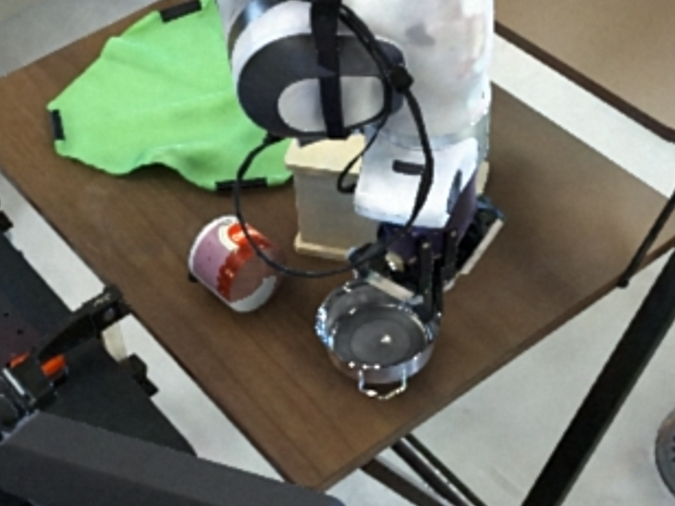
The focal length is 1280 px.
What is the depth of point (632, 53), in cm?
112.3
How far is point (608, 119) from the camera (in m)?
2.281
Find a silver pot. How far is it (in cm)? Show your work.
Pixel: (373, 329)
Endpoints: (318, 317), (429, 358)
Span in the image = √((429 - 318)² + (358 - 317)²) = 118 px
Actual span ≈ 9.7 cm
Depth = focal length · actual span / span in the image = 1280 · 9.7 / 118 = 105.2 cm
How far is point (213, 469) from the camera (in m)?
0.622
